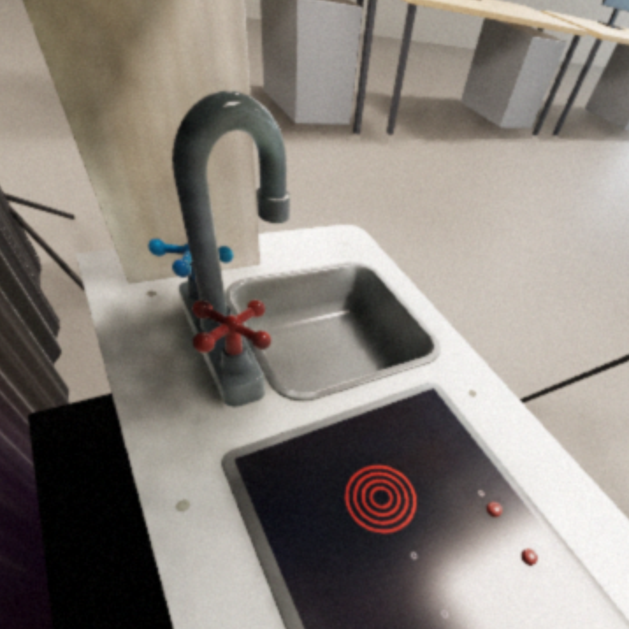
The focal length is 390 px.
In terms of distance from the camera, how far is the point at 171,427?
280mm

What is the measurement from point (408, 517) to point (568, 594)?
0.11 metres

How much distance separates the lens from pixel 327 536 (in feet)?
0.71

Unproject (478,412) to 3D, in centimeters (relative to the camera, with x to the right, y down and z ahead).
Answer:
(14.3, 8.5, 30.4)

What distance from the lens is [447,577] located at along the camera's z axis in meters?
0.20

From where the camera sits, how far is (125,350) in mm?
336

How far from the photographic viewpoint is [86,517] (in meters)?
0.58

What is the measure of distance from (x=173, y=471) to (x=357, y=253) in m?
0.32

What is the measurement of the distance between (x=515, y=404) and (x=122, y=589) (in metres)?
0.56

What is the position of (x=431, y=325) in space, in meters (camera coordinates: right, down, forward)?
(0.123, 0.016, 0.389)

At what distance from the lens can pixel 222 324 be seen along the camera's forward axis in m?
0.28

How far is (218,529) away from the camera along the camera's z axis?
0.22m

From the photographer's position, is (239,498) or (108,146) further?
(108,146)

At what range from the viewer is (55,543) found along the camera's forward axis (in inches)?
21.59

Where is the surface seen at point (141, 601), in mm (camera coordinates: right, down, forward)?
(-233, 392, 485)

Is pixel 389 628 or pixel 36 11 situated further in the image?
pixel 36 11

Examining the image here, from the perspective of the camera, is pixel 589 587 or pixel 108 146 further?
pixel 108 146

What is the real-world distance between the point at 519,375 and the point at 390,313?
4.276 ft

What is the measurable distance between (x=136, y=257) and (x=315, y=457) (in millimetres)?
243

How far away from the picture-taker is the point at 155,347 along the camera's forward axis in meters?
0.34

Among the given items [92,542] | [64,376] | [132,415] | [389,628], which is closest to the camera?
[389,628]

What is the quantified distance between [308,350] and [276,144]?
20.5cm

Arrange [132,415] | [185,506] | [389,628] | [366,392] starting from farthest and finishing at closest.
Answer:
[366,392] → [132,415] → [185,506] → [389,628]
